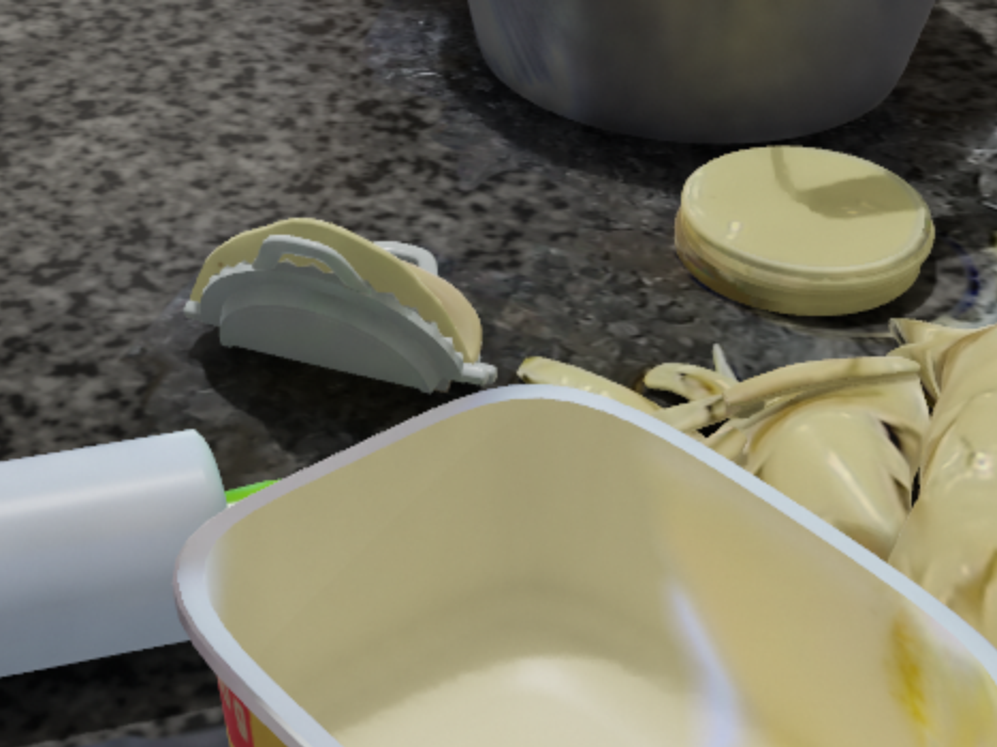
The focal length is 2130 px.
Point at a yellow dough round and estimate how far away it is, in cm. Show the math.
Pixel: (833, 205)
Opposite edges: (683, 213), (930, 213)
Size in the image = 930 - 683 = 247 px
True size: about 7.4 cm
Depth = focal length * true size / size in the image = 2130 * 7.4 / 247 = 63.8 cm
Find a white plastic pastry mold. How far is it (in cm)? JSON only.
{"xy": [372, 338], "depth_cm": 55.3}
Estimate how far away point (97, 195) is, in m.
0.668
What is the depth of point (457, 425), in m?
0.406
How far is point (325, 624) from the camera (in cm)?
40.5
